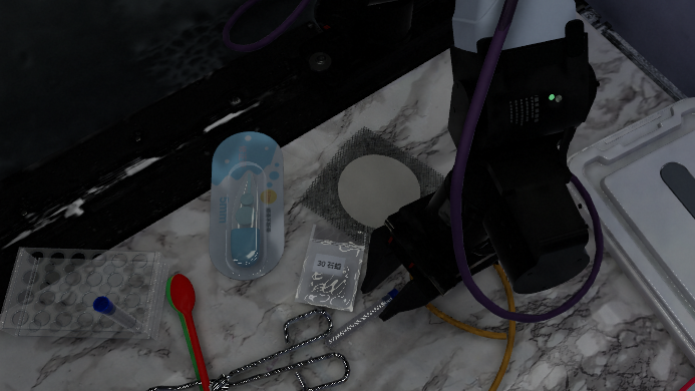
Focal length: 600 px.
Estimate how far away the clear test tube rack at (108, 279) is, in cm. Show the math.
Real size ≈ 8.2 cm
Edges: (83, 337), (85, 249)
Apparent size = √((85 - 83)² + (337 - 249)²) = 88 px
Distance = focal length · real size / apparent size = 600 · 8.2 / 88 = 55.9 cm
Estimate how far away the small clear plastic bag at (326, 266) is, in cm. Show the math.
Real size ≈ 5.7 cm
Edges: (303, 262), (359, 273)
Apparent size = √((359 - 303)² + (273 - 262)²) = 57 px
Distance = focal length · real size / apparent size = 600 · 5.7 / 57 = 60.0 cm
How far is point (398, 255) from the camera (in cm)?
49.5
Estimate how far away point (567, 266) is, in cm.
39.7
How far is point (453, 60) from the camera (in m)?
0.388
